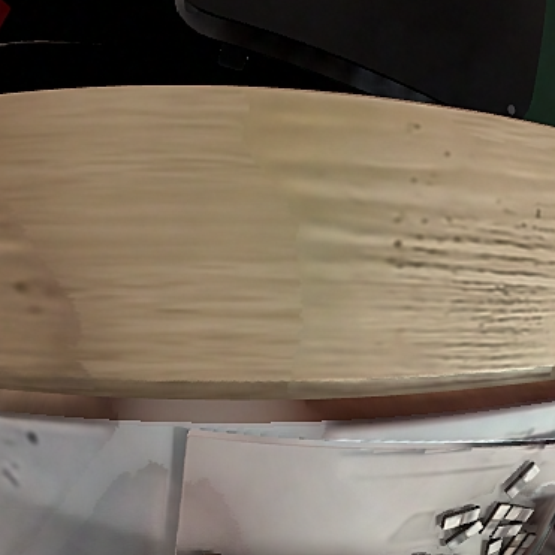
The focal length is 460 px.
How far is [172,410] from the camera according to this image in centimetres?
12.7

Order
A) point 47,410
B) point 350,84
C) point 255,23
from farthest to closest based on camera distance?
point 350,84
point 255,23
point 47,410

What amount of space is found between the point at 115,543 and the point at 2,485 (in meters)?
0.044

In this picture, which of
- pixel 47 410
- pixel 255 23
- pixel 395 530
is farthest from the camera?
pixel 255 23

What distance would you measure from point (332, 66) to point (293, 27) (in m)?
0.122

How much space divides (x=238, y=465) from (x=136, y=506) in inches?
1.47

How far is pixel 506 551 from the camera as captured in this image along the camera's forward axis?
0.516 feet

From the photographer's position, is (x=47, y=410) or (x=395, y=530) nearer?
(x=47, y=410)

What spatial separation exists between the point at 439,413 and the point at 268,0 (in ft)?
1.518

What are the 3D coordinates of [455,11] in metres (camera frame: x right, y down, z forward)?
(0.235, -0.325, 0.477)

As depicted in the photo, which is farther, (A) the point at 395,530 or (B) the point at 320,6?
(B) the point at 320,6

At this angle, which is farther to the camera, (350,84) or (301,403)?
(350,84)

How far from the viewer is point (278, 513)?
13.3 centimetres

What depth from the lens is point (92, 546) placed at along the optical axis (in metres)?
0.130

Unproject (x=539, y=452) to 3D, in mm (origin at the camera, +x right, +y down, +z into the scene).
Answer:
(103, 66, 148)

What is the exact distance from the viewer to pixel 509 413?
14.4 centimetres

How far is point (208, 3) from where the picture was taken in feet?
1.411

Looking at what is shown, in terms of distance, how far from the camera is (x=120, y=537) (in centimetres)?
13.1

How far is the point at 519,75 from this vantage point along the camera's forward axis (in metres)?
0.511

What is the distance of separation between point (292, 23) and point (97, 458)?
0.475 meters

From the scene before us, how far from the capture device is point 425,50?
483 mm

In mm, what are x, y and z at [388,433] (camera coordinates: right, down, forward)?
(36, 48, 136)

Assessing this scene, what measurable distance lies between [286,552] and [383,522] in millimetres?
35
